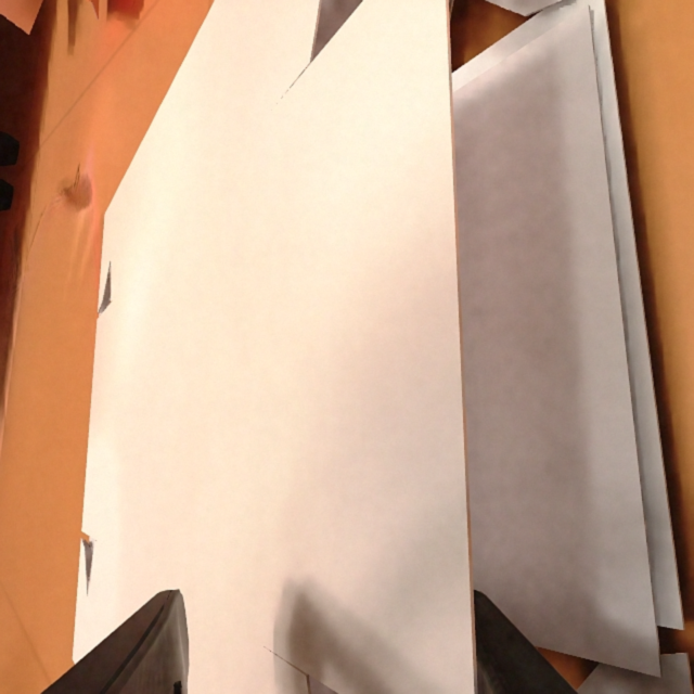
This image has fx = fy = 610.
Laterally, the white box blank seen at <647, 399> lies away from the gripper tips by 0.051m to the right.
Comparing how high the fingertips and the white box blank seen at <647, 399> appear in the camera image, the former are lower.
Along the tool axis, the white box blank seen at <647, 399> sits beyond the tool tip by 0.015m.
